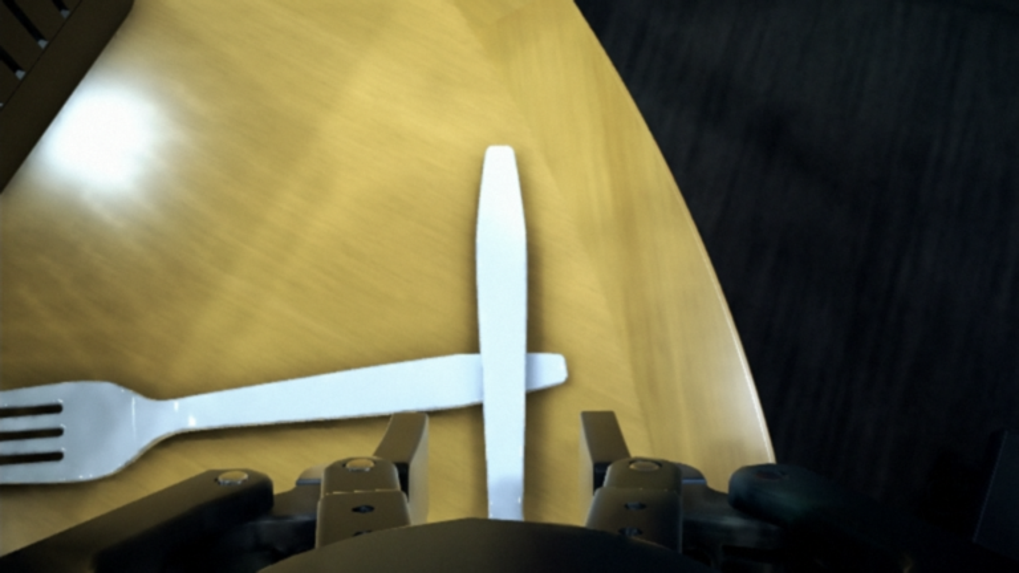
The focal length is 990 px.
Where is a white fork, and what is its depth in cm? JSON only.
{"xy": [499, 399], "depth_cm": 24.6}
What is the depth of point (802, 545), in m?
0.15
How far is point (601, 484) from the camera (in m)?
0.17
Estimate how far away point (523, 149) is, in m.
0.28
